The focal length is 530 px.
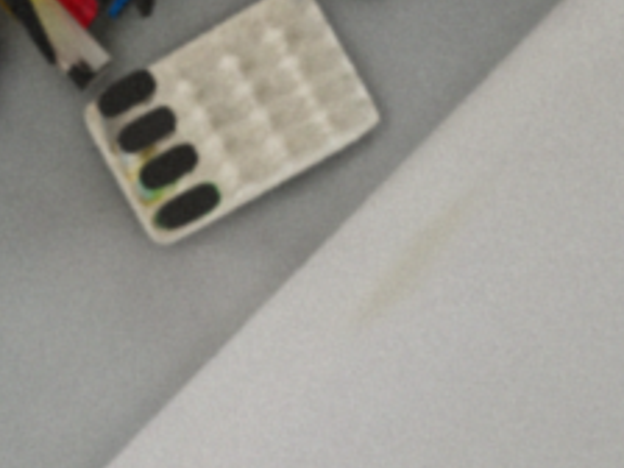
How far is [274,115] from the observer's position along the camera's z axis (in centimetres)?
26.1

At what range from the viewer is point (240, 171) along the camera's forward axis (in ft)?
0.838

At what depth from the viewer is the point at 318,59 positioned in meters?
0.268

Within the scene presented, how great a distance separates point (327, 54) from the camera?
0.882 ft

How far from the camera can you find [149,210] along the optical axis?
9.22 inches

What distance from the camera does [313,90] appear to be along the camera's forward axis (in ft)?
0.875

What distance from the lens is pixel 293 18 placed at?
264 mm

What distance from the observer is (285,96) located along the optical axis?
259 mm
